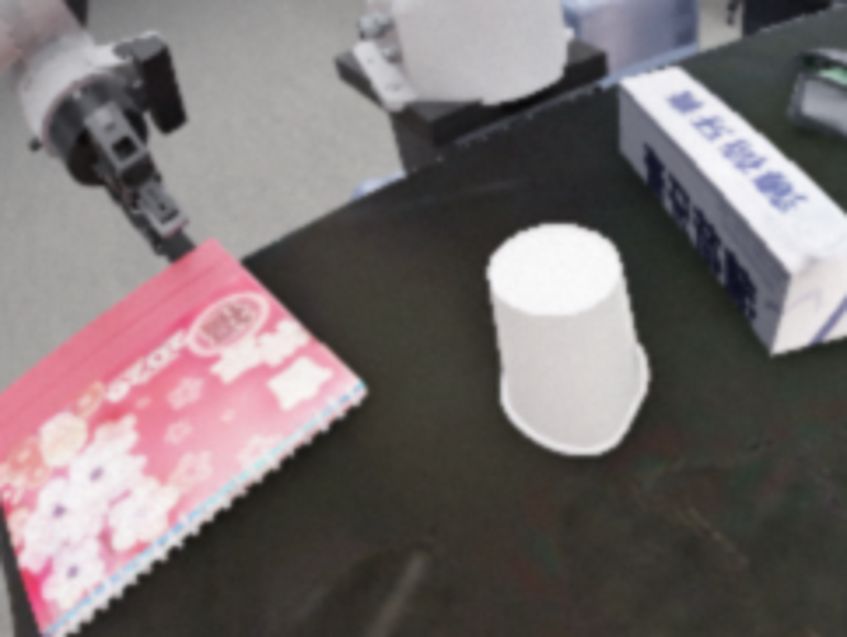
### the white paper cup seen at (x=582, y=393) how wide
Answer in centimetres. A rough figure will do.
Probably around 6cm.

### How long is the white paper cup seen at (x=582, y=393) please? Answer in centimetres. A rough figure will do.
10cm end to end.

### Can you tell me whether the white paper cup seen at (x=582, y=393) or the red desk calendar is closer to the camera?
The white paper cup is in front.

